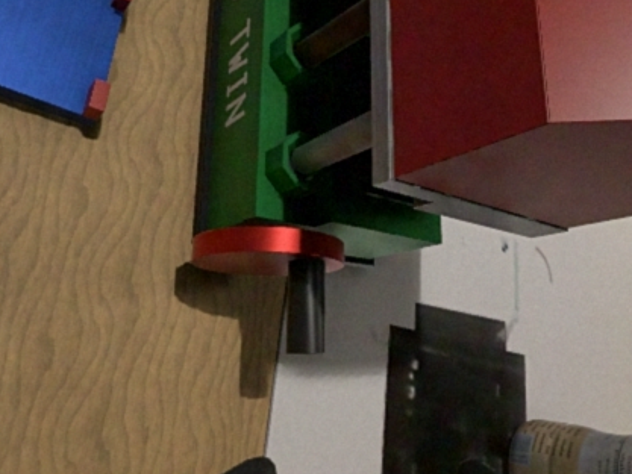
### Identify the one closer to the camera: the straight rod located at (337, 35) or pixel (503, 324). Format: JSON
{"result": "straight rod located at (337, 35)"}

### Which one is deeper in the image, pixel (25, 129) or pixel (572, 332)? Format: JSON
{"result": "pixel (572, 332)"}

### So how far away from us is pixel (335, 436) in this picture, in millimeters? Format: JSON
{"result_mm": 285}

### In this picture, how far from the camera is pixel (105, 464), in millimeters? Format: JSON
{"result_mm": 218}

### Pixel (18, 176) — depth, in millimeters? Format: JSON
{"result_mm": 217}

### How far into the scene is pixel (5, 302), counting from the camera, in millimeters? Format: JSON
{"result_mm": 207}

